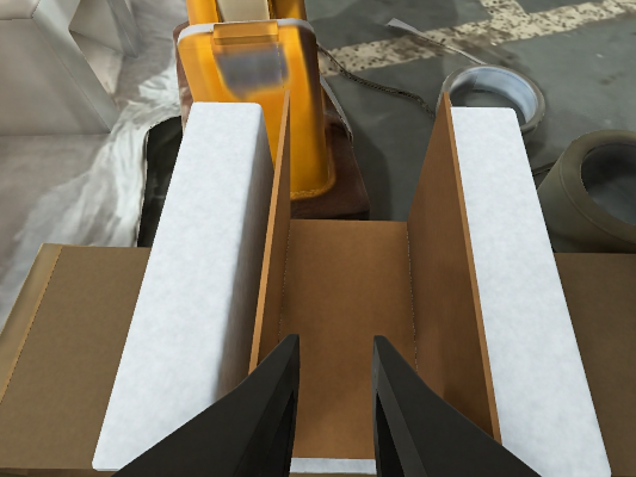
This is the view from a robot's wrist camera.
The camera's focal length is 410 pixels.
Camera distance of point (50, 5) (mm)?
I'd estimate 281mm.
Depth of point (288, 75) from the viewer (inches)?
I'd say 7.7in.
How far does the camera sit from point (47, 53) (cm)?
It's 28.4cm away.
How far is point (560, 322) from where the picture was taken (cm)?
Somewhere near 11.4cm.
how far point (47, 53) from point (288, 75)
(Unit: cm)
About 19.3cm.
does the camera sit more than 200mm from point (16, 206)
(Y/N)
Y
